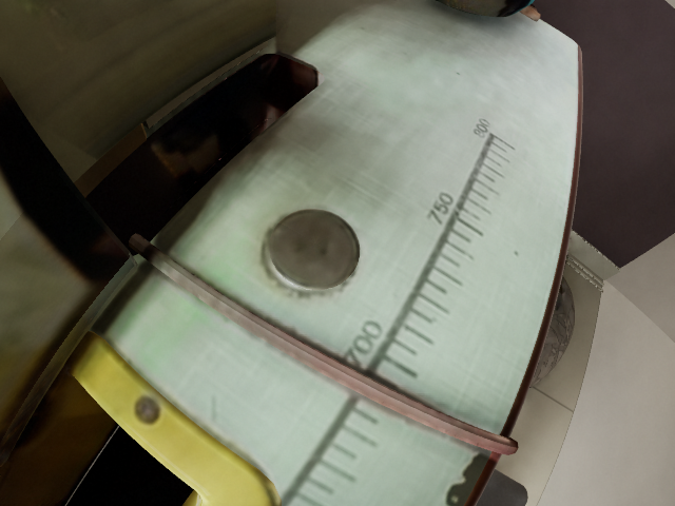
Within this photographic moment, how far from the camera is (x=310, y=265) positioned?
89mm

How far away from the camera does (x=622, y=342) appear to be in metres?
0.93

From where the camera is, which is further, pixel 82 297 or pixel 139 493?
pixel 139 493

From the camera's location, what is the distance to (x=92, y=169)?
0.286ft

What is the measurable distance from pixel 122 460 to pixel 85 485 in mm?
25

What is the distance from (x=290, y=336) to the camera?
78mm

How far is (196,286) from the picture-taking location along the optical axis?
80 mm

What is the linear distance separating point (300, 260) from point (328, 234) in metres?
0.01

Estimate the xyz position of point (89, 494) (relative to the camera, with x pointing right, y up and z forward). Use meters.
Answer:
(-0.104, -0.102, 0.094)

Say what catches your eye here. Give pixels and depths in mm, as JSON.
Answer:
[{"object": "round metal disc", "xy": [328, 249], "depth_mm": 92}, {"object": "pink cord", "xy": [508, 447], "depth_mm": 69}]

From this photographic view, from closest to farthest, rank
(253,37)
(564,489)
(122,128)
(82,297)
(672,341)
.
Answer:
(82,297)
(122,128)
(253,37)
(564,489)
(672,341)

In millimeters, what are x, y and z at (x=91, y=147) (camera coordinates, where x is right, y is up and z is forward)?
(-65, 28, 72)

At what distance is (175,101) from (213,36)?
0.03m

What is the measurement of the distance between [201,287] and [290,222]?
0.03 metres

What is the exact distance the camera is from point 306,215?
0.316 ft

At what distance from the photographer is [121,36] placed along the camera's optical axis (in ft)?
0.20

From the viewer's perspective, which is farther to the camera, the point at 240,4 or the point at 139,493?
the point at 139,493

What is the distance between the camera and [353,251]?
94 mm
